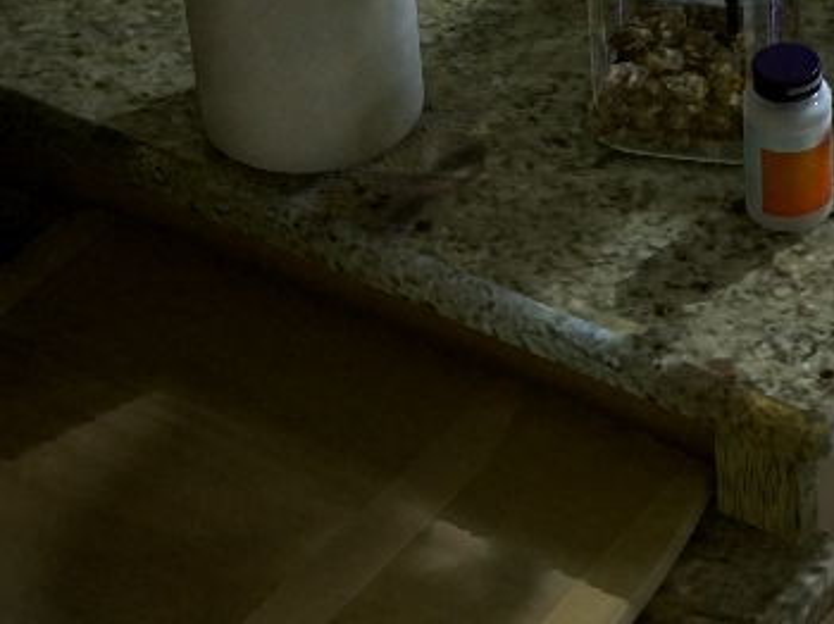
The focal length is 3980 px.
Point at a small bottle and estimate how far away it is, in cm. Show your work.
Location: (787, 167)
Edges: (743, 157), (831, 154)
Size in the image = √((831 − 743)² + (157 − 154)²) = 88 px
Actual size ≈ 5.0 cm
Depth = focal length × actual size / size in the image = 3980 × 5.0 / 88 = 226.1 cm
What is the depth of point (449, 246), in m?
2.299
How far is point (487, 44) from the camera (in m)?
2.453
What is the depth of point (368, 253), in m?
2.306
